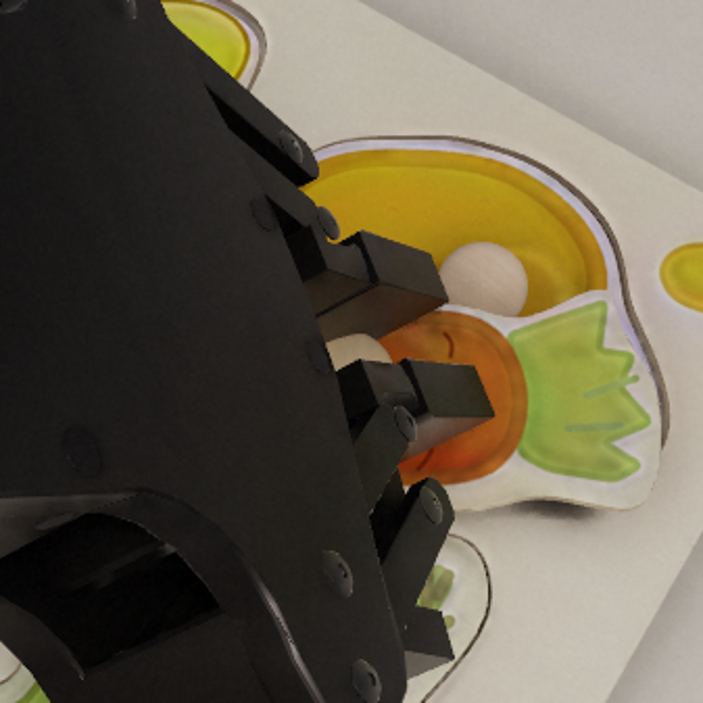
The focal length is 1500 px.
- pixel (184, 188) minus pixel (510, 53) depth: -10 centimetres
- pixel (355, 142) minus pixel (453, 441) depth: 3 centimetres
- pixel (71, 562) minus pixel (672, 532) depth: -9 centimetres
